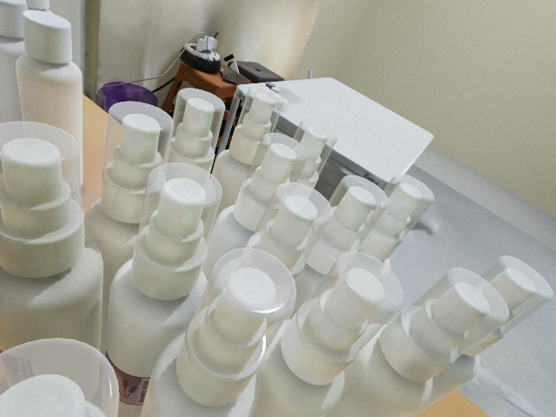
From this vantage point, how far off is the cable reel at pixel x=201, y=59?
Roughly 1505 mm.
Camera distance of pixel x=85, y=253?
The depth is 118 mm.
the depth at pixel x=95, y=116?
Its depth is about 377 mm.
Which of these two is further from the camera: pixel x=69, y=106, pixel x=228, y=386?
pixel x=69, y=106
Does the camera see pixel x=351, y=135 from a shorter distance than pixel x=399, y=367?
no
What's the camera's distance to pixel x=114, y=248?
Approximately 130 mm.
